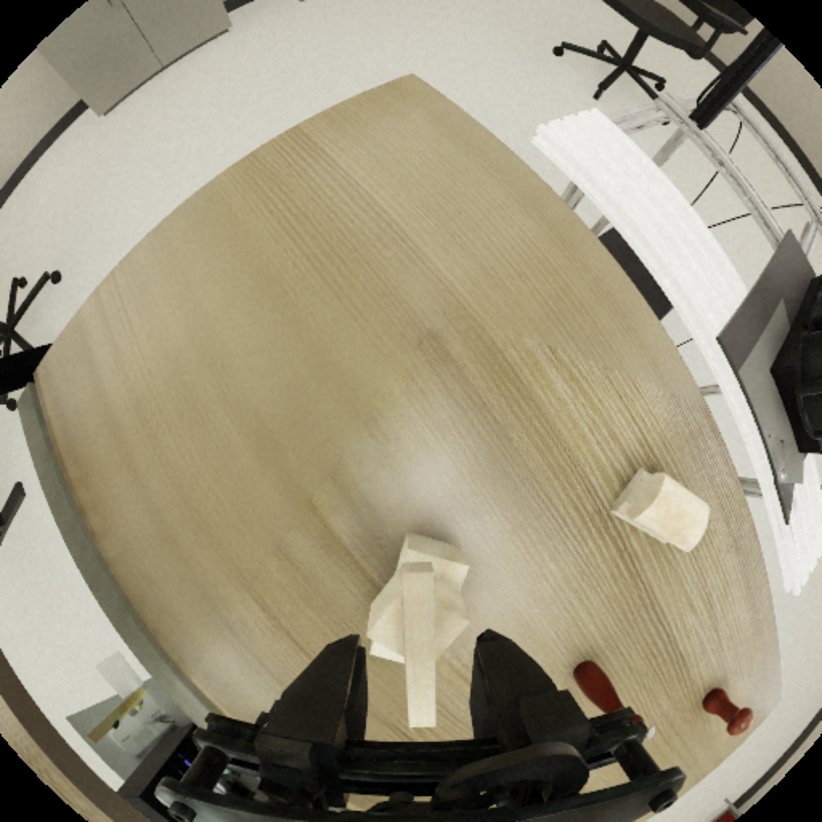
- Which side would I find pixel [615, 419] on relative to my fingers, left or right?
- right
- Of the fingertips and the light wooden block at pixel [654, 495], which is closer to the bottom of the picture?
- the fingertips
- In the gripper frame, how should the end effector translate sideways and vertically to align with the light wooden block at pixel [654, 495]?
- right by 12.4 cm; up by 3.7 cm
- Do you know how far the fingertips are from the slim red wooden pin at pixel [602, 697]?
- 14.3 cm
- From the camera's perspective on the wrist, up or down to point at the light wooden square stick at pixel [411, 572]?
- up
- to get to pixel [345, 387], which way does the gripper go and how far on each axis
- left by 3.6 cm; up by 9.4 cm; forward by 8.7 cm
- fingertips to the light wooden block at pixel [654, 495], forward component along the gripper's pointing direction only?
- 6.1 cm
